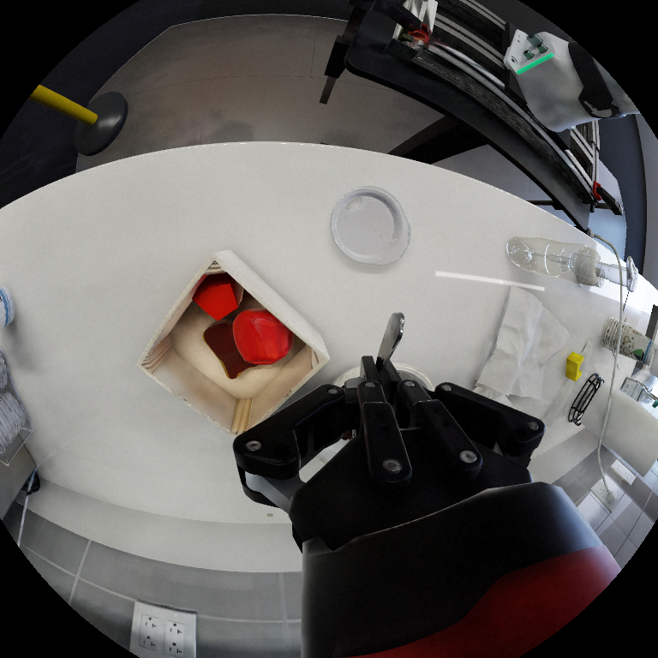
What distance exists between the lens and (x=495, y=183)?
108.7 cm

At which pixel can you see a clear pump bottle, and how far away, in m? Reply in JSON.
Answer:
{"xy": [551, 256], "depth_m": 0.221}

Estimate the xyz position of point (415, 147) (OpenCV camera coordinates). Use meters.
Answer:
(0.231, -0.481, 0.552)

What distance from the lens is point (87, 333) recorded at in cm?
23.1

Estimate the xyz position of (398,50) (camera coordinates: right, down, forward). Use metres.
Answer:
(0.090, -0.359, 0.189)

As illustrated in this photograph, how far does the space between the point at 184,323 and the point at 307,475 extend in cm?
28.6

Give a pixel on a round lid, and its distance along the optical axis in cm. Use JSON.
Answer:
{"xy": [361, 245], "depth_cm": 25.7}

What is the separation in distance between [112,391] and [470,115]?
2.098ft

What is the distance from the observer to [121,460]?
30.3cm

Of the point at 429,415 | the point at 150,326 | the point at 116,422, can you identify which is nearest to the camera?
the point at 429,415

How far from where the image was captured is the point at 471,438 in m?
0.103

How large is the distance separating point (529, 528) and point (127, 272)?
33.4cm

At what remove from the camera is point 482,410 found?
99mm

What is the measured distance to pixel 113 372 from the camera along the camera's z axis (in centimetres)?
25.5

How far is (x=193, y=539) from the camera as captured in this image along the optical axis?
335 mm

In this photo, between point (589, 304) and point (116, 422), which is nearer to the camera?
point (116, 422)

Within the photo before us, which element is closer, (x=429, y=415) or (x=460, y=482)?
(x=460, y=482)

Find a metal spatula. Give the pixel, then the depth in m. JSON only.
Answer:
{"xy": [389, 343], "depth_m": 0.133}

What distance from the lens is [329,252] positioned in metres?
0.256

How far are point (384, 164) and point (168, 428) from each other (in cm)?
42.1
